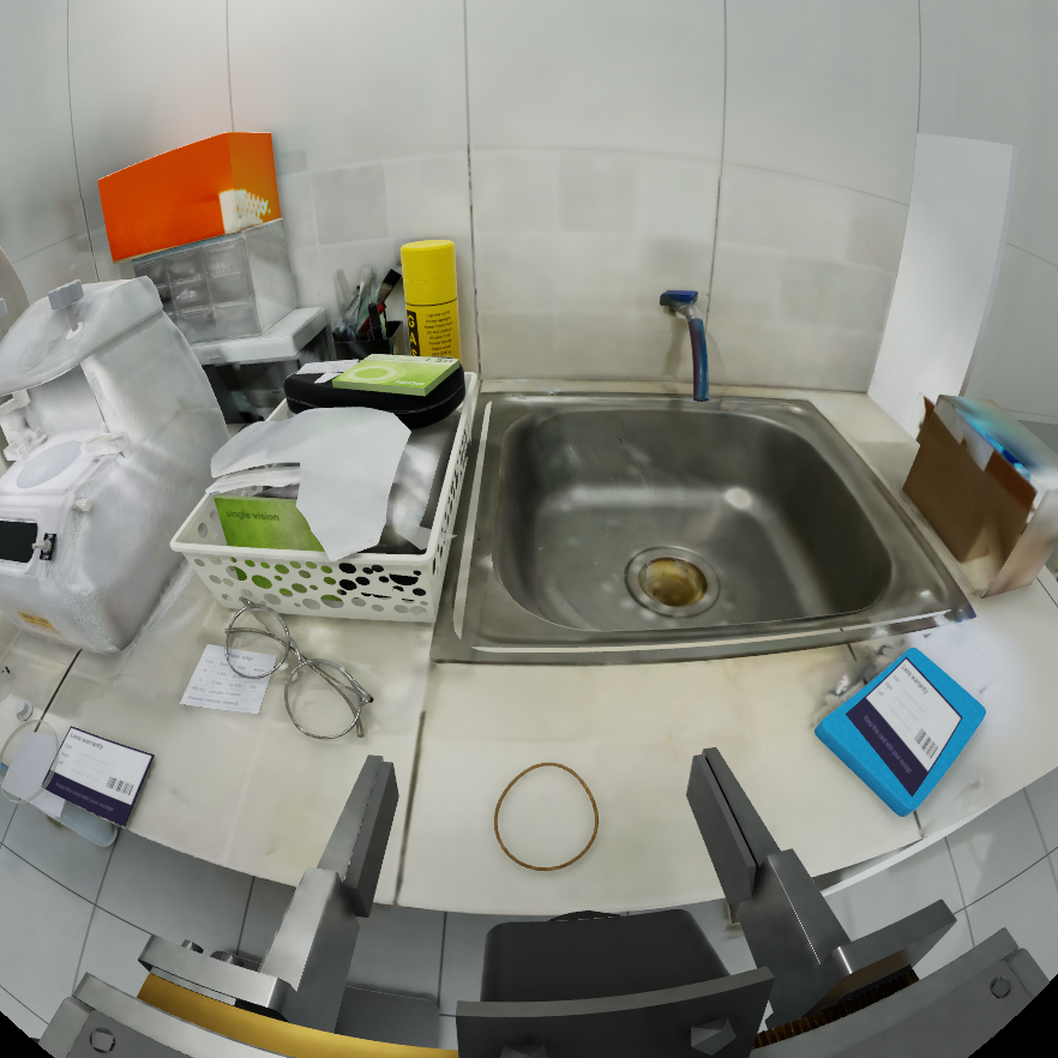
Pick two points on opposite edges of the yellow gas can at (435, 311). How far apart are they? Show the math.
Real span ≈ 6.2 cm
Edge pixels: (406, 313), (458, 310)
Span in the image = sqrt((458 - 406)^2 + (313 - 310)^2) = 52 px
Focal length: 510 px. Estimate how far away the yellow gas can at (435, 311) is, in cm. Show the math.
Depth = focal length * real span / span in the image = 510 * 6.2 / 52 = 60.8 cm
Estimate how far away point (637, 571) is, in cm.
58.9
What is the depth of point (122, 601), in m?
0.308
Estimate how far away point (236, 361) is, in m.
0.556
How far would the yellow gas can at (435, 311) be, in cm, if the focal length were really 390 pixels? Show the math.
Depth = focal length * real span / span in the image = 390 * 6.2 / 52 = 46.5 cm
